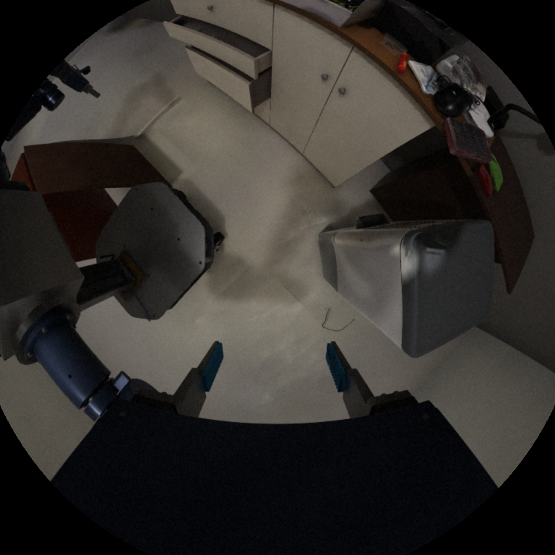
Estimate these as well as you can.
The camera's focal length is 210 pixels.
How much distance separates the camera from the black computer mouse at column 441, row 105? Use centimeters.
About 23.6 cm

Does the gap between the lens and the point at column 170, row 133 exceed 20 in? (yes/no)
Yes

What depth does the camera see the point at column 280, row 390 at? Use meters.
About 1.448 m

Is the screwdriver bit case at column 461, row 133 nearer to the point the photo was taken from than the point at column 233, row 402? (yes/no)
Yes

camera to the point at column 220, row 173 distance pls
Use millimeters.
About 1128 mm

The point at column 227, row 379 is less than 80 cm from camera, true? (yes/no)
No

